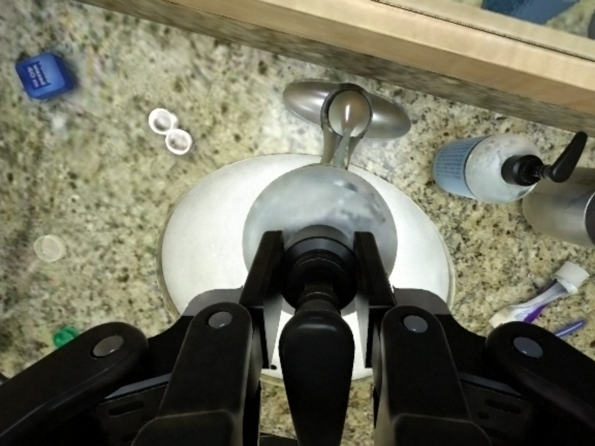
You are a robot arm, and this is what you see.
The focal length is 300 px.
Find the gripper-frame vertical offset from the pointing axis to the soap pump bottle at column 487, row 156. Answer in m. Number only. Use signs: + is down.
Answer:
0.011
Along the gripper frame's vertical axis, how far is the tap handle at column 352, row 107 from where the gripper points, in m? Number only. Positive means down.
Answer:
-0.025
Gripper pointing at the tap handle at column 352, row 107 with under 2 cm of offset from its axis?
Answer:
no
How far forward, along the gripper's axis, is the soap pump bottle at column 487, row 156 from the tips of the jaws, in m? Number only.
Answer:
0.182
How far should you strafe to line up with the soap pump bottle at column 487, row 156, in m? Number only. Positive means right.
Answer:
0.149
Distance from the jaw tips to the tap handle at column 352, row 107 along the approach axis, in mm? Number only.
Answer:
225
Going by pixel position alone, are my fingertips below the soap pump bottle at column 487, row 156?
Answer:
yes
